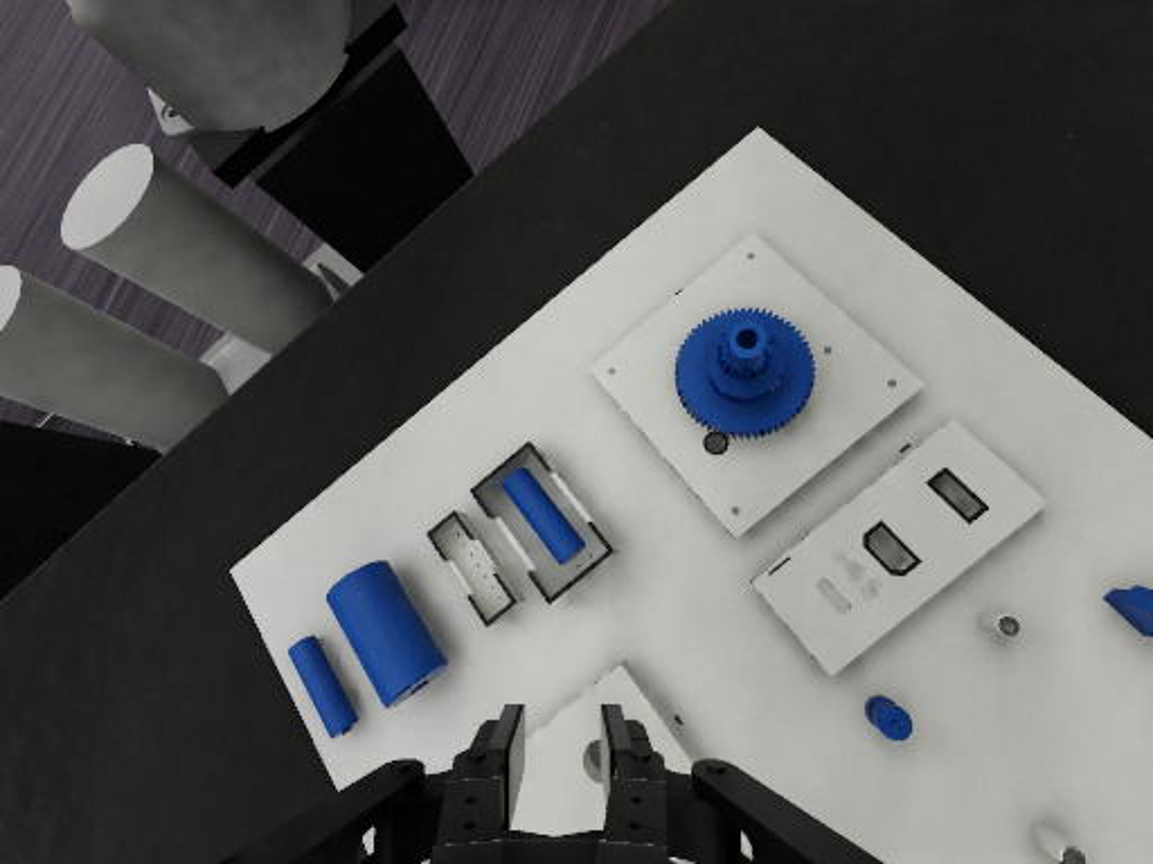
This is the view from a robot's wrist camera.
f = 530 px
1. What width must the gripper clear to close on the small blue gear at [742, 338]?
~0.026 metres.
2. Distance of the large blue gear at [773, 408] from the lens?
~0.237 metres.
3. Report the longest visible dimension of the thick blue cylinder at [383, 606].
~0.064 metres.
4. which one closer to camera, the thick blue cylinder at [383, 606] or the small blue peg at [883, 718]?
The small blue peg.
5. Depth estimate for the small blue gear at [742, 338], please.
~0.223 metres.
